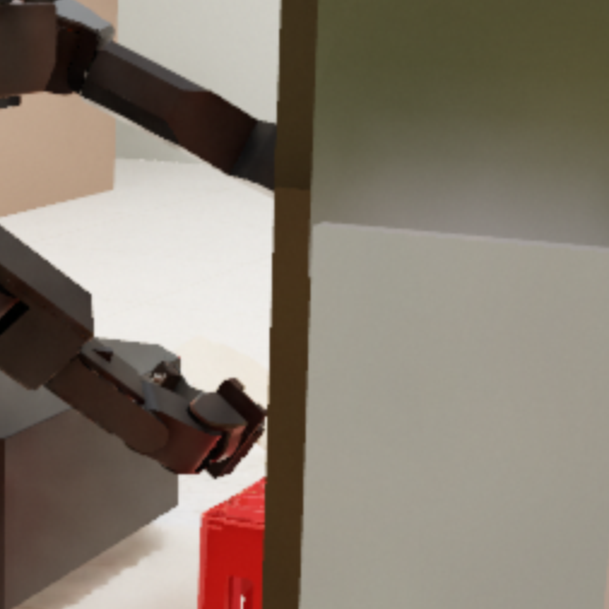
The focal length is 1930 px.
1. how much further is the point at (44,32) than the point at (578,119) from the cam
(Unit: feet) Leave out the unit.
3.8
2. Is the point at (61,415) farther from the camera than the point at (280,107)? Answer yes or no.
yes
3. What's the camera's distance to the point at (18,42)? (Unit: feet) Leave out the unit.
7.8
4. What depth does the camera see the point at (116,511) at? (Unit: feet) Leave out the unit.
8.1
